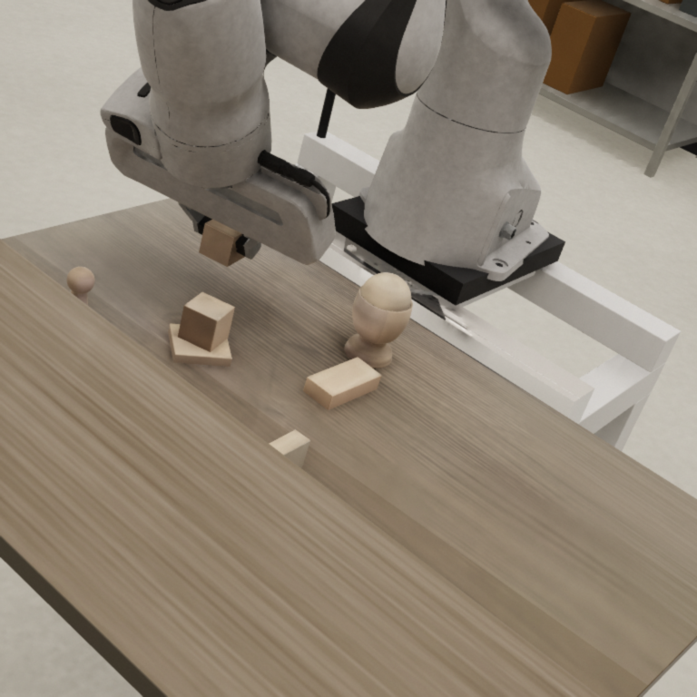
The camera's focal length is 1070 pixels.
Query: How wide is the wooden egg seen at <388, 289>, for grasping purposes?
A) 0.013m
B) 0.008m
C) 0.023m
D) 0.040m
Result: D) 0.040m
